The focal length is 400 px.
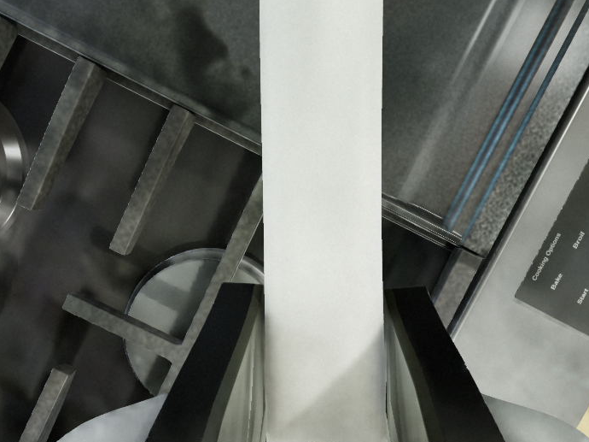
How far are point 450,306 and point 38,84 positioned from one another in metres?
0.306

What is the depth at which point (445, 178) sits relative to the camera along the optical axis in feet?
0.756

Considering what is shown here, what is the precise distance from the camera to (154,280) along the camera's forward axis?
0.270m

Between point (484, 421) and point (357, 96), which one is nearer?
point (484, 421)

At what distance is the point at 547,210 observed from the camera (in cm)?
23.7

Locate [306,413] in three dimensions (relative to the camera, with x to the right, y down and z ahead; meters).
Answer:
(0.002, 0.031, 0.061)

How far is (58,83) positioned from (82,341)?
180 millimetres

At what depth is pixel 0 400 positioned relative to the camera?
0.954ft

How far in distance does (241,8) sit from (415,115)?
115 millimetres

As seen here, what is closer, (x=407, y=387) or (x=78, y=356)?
(x=407, y=387)

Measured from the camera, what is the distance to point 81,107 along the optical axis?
0.240m

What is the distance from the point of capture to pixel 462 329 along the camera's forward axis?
0.238 m

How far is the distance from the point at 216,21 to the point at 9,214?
0.196 meters

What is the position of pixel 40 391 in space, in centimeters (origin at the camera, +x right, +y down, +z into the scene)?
(-18.1, 12.4, 29.6)

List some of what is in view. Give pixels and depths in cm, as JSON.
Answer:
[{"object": "white ladle", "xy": [317, 138], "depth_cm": 5.8}, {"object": "black stovetop grate", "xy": [45, 171], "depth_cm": 23.7}]

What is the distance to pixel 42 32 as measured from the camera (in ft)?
0.786

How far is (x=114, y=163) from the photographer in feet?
0.946

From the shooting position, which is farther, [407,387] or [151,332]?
[151,332]
